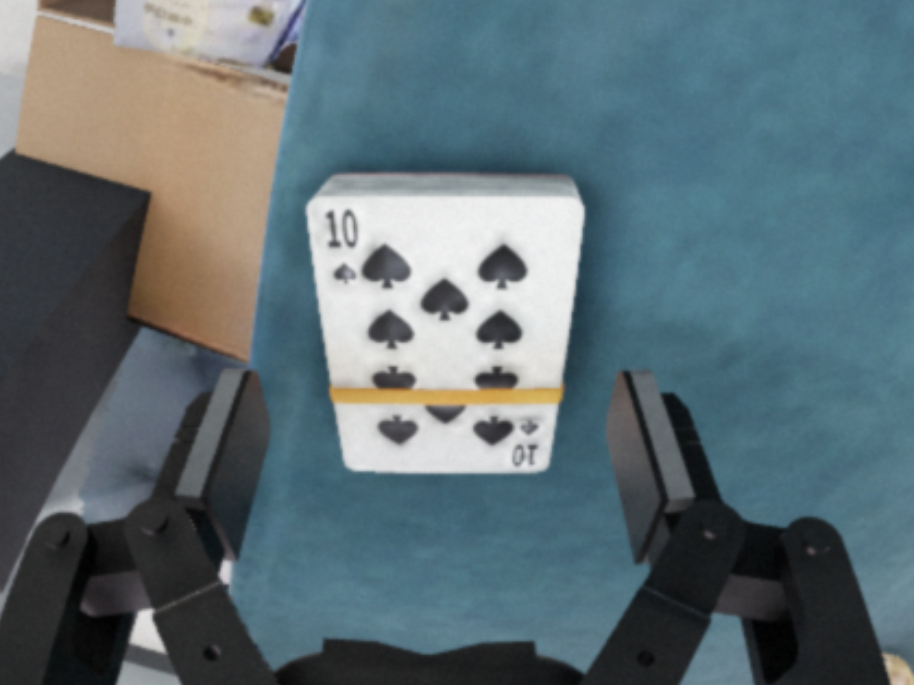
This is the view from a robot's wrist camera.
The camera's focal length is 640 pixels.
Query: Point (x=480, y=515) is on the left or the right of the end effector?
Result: I'm going with right.
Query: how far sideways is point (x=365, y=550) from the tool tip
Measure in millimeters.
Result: 30 mm to the left.
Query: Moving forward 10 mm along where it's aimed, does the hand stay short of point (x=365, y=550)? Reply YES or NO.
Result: YES
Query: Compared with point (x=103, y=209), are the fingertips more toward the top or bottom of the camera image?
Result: The fingertips are closer to the bottom edge than point (x=103, y=209).
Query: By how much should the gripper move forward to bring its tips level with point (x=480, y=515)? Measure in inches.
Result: Approximately 1.1 in.
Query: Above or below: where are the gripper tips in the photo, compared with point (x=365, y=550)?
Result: The gripper tips appear above point (x=365, y=550) in the photo.
